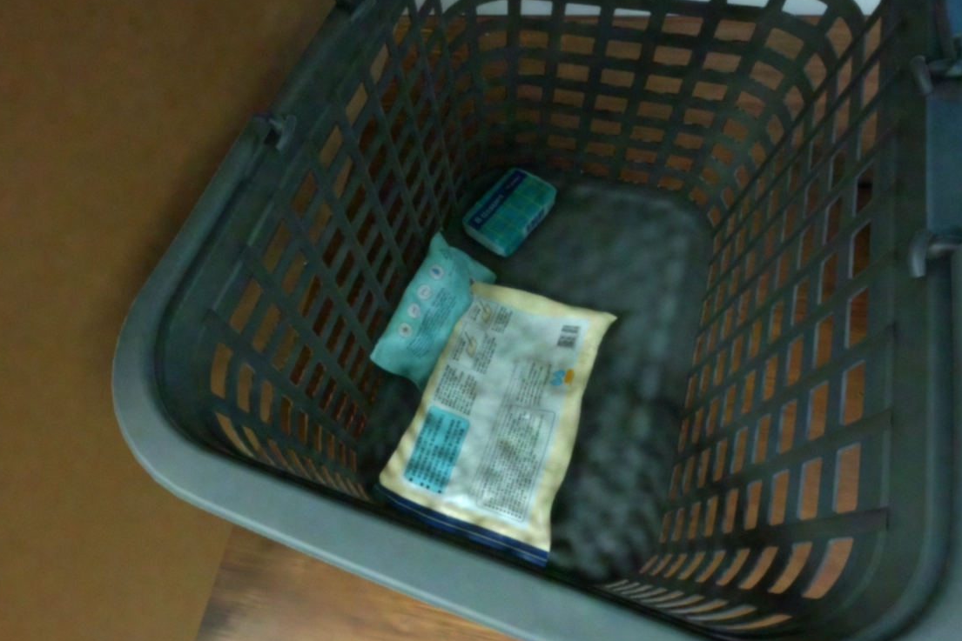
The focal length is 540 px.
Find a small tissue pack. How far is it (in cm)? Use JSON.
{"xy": [505, 212], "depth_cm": 50.2}
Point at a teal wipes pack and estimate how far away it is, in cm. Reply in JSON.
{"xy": [433, 281], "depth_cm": 43.3}
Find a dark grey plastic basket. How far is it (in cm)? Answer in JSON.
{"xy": [920, 356], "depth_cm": 18.6}
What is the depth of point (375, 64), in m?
0.66
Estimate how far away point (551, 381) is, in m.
0.42
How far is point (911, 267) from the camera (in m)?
0.20
